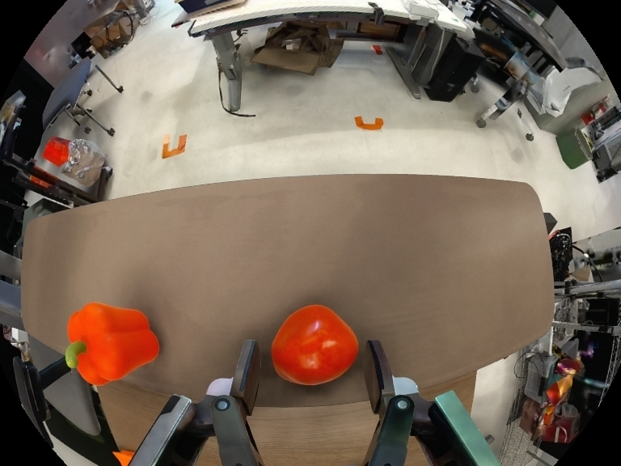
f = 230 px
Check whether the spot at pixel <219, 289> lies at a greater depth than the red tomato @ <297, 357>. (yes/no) Yes.
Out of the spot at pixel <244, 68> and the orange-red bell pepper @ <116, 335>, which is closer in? The orange-red bell pepper @ <116, 335>.
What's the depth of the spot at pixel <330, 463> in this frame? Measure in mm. 211 mm.
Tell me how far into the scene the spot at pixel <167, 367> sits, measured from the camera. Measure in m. 0.121 m.
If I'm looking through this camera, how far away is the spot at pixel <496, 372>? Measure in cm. 85.1 cm.
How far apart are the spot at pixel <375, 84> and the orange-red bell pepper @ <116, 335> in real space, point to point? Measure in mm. 1535 mm.
